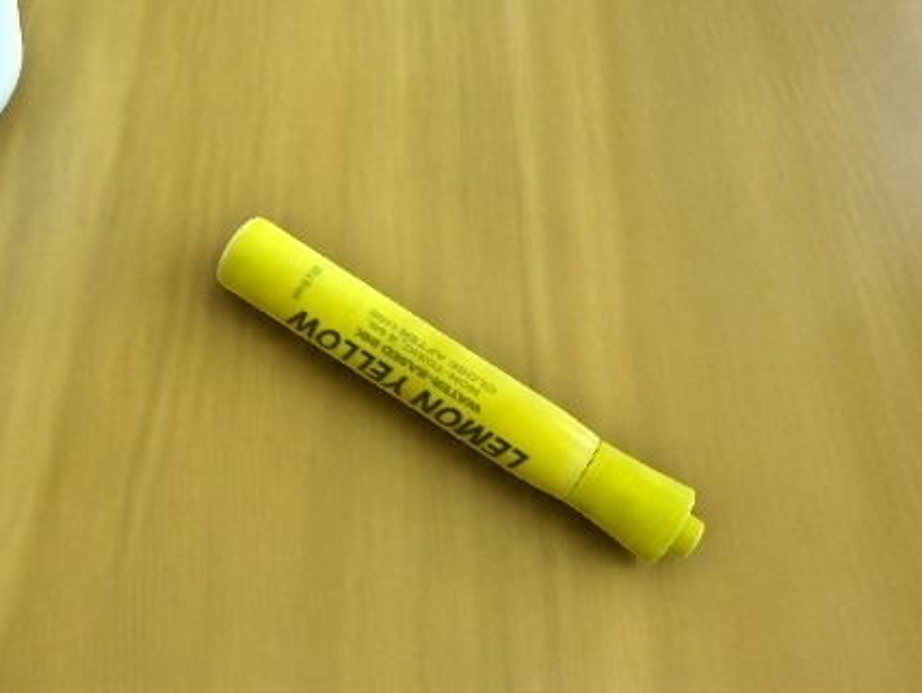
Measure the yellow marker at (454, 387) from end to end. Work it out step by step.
Real size ≈ 9.3 cm
Edge pixels: (227, 242), (584, 471)
Size in the image = √((584 - 227)² + (471 - 242)²) = 424 px
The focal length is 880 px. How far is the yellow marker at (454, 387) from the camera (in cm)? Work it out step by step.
Depth = focal length × real size / size in the image = 880 × 9.3 / 424 = 19.3 cm
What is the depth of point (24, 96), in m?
0.229
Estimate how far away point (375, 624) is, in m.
0.181
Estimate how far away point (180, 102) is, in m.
0.234
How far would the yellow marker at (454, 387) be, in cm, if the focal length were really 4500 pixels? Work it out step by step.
Depth = focal length × real size / size in the image = 4500 × 9.3 / 424 = 98.7 cm
